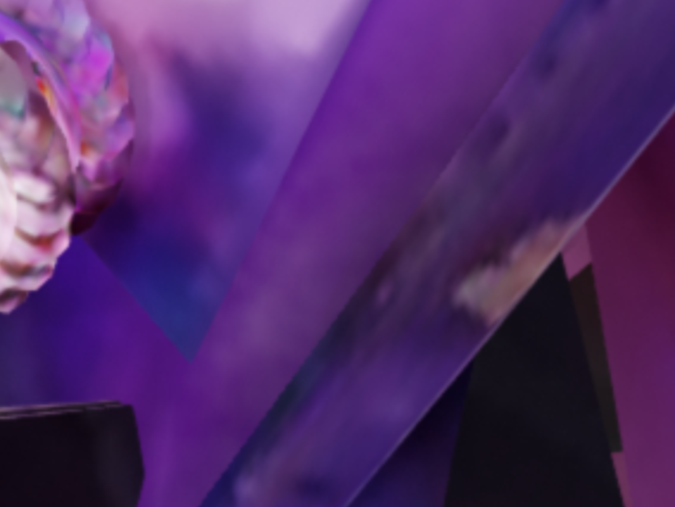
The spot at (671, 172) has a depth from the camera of 23.0 inches.
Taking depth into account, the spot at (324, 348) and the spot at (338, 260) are 0.5 inches apart.
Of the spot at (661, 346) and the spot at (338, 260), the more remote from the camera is the spot at (661, 346).
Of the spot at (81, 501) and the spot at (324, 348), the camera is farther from the spot at (324, 348).
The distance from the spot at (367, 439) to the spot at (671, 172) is 19.3 inches.
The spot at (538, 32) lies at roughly 4.2 inches from the camera.
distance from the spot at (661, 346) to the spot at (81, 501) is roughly 17.8 inches
